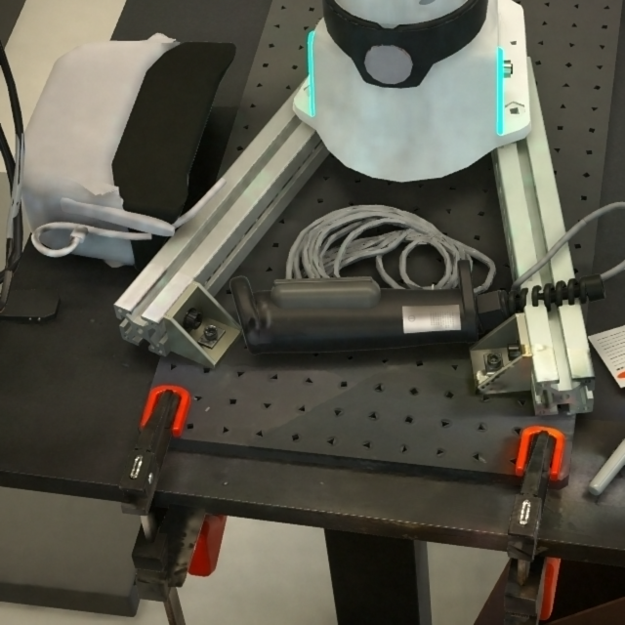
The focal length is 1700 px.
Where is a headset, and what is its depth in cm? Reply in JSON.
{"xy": [106, 144], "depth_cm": 129.6}
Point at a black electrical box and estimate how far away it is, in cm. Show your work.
Pixel: (306, 304)
Edge pixels: (238, 318), (526, 296)
Apparent size = sqrt((526 - 238)^2 + (318 - 296)^2) = 289 px
Actual size: about 20.6 cm
Depth = focal length * actual size / apparent size = 1700 * 20.6 / 289 = 121.2 cm
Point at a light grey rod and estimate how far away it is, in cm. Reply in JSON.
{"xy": [610, 467], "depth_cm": 114.9}
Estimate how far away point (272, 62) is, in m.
1.447
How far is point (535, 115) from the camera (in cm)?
132.2
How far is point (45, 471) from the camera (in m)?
1.201
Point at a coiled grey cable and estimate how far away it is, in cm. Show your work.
Pixel: (314, 261)
Edge pixels: (297, 238), (485, 255)
Apparent size = sqrt((485 - 297)^2 + (255 - 238)^2) = 189 px
Actual size: about 14.2 cm
Depth = focal length * actual size / apparent size = 1700 * 14.2 / 189 = 127.7 cm
